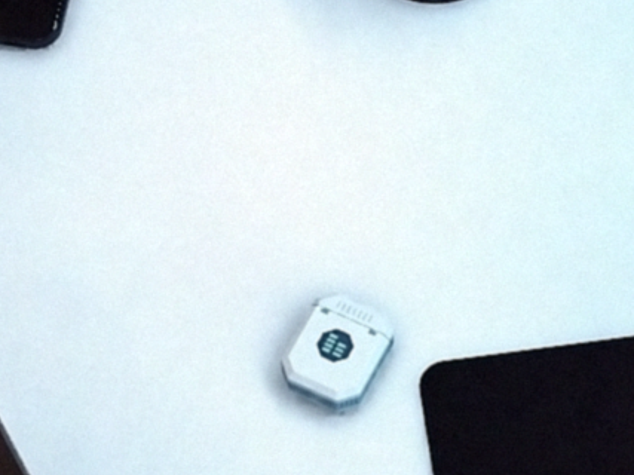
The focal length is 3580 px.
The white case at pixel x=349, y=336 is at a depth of 180 cm.
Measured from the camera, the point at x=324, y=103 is 189 cm away.
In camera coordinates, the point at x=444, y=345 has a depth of 182 cm.
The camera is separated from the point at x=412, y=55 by 190 cm.
